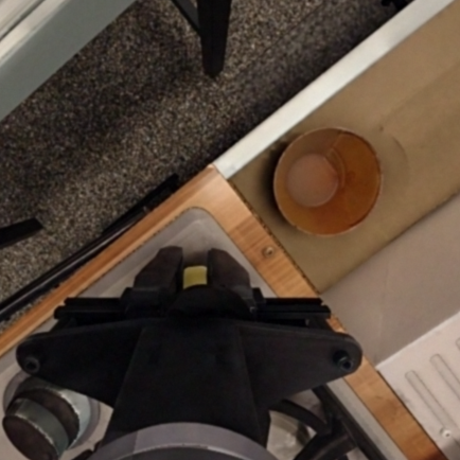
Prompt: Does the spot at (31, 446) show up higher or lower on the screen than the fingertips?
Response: In the shot, the spot at (31, 446) appears lower than the fingertips.

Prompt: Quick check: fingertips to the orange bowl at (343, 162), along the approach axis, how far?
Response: That'd be 0.101 meters.

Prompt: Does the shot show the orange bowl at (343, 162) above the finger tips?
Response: Yes.

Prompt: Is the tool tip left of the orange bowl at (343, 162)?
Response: Yes.

